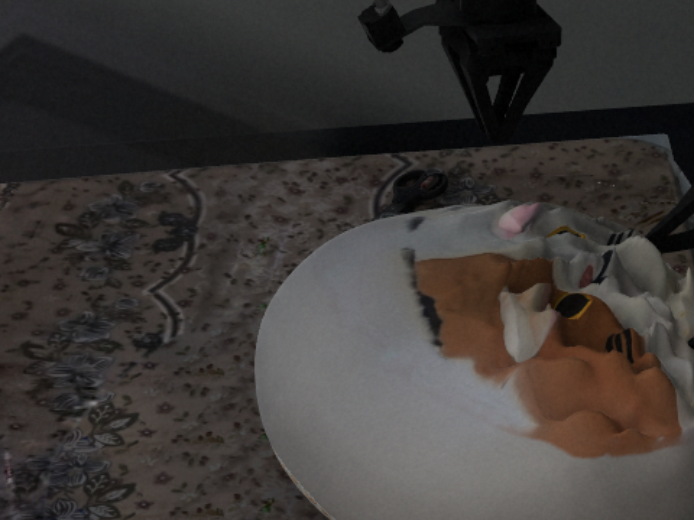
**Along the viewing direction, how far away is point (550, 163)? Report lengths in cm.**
It's roughly 268 cm from the lens.

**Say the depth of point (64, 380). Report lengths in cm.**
I'd estimate 244 cm.

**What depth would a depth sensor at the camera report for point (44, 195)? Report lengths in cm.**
I'd say 269 cm.

